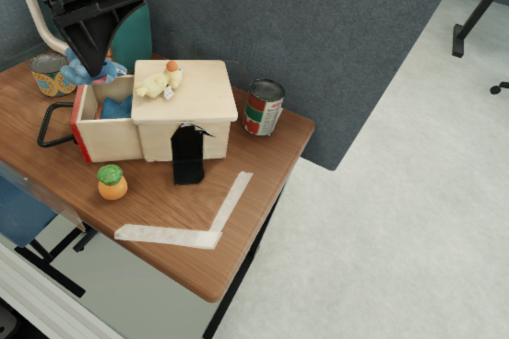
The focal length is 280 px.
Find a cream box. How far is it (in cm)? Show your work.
Position in the image: (199, 90)
Edges: (184, 59), (184, 184)
Size in the image = 184 - 59 = 125 px
Real size ≈ 20.8 cm
Depth = focal length × real size / size in the image = 280 × 20.8 / 125 = 46.6 cm
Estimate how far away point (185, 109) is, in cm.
40.3
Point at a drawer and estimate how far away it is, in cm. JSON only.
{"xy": [104, 147], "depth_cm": 43.0}
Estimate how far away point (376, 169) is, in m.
1.409
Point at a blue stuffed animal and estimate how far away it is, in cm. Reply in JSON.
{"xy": [78, 79], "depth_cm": 36.4}
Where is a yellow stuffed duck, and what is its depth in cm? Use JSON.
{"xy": [158, 84], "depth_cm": 39.7}
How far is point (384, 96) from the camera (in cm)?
183.0
